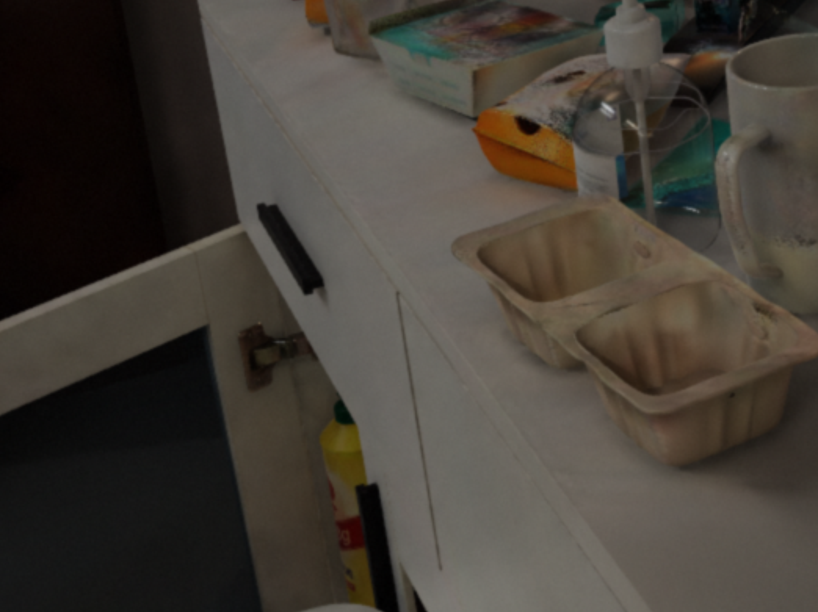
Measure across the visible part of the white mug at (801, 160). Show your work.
Physical size ≈ 14.3 cm
Endpoints: (795, 34), (810, 314)
Size in the image = sqrt((810 - 795)^2 + (314 - 34)^2) = 280 px
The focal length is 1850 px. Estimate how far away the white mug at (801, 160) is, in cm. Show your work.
Depth = focal length * physical size / size in the image = 1850 * 14.3 / 280 = 94.5 cm
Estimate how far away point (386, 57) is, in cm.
128.0
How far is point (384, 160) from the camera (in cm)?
117.2
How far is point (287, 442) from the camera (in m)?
1.693
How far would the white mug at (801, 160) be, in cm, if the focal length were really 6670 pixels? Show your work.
Depth = focal length * physical size / size in the image = 6670 * 14.3 / 280 = 340.6 cm
